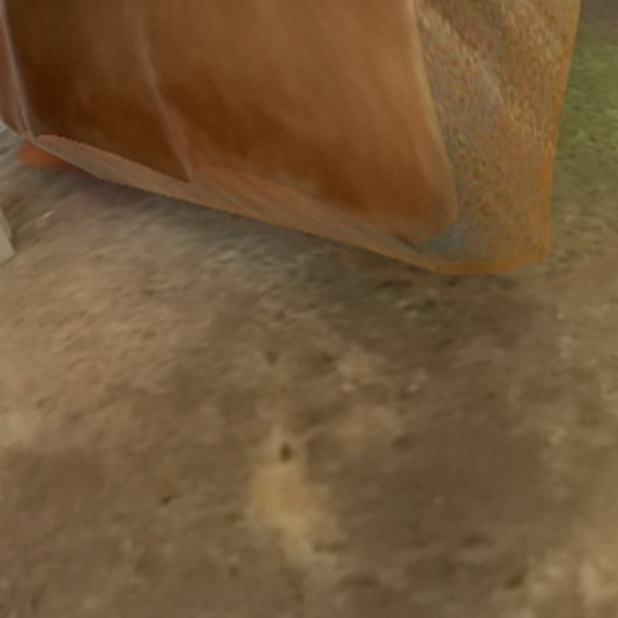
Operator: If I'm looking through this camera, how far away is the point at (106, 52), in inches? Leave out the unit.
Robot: 21
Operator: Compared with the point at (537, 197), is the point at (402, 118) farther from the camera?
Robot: no
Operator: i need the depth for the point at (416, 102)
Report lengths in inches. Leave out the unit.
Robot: 16
